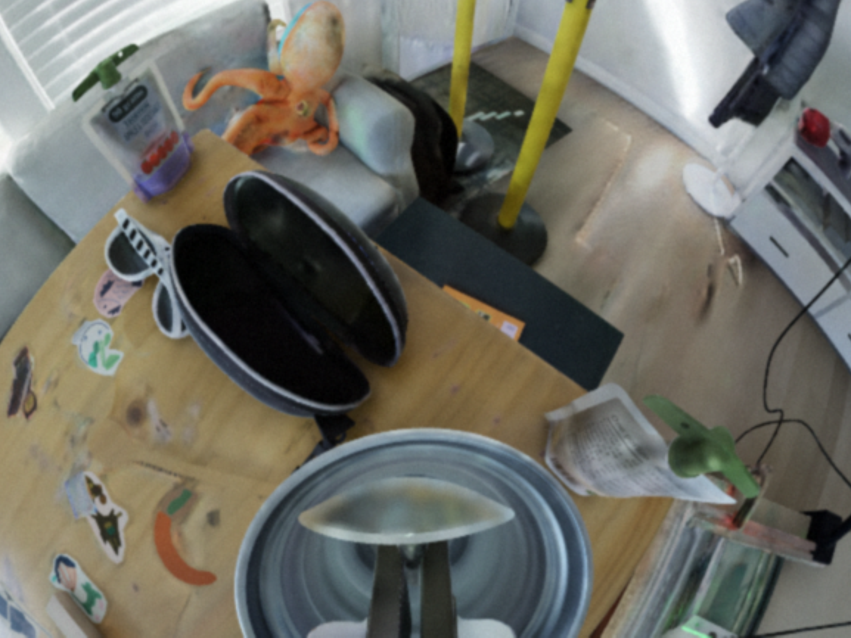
What is the current distance between the fingertips and the pouch near x=136, y=148? In millimetres, please.
329
camera view, up or down, to get the fingers pointed at the black case near x=226, y=307
up
Which way must you shift to be aligned with the black case near x=226, y=307: left or right?
left
In this picture, how far from the camera is the black case near x=226, y=307? In millimetres, please.
229
